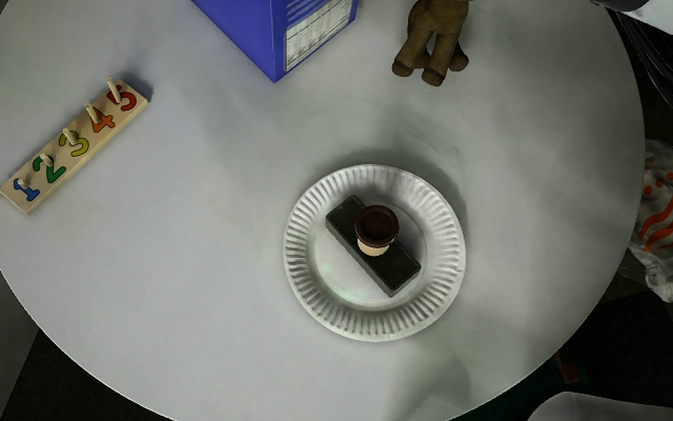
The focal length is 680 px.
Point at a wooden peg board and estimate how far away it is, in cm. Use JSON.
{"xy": [118, 109], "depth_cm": 88.9}
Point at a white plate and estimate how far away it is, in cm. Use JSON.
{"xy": [365, 311], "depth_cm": 82.0}
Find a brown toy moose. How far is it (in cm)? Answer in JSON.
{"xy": [428, 14], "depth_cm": 85.2}
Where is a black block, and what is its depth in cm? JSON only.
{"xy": [383, 273], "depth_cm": 80.5}
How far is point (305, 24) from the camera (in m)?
0.862
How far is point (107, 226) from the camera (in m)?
0.845
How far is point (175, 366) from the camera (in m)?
0.788
